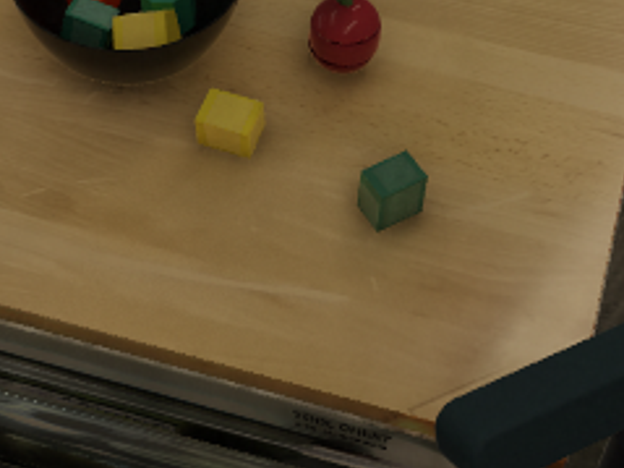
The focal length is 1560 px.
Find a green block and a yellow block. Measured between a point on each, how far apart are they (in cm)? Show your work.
Green block: at (405, 179), depth ≈ 103.6 cm
Yellow block: at (231, 124), depth ≈ 106.8 cm
Gap across the image ≈ 12.4 cm
Depth gap = 106.8 - 103.6 = 3.2 cm
Total distance = sqrt(gap across the image^2 + depth gap^2) = sqrt(12.4^2 + 3.2^2) = 12.8 cm
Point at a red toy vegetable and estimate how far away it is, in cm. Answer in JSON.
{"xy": [351, 19], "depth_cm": 110.0}
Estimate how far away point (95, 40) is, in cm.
112.0
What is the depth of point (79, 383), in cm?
105.5
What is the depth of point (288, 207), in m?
1.069
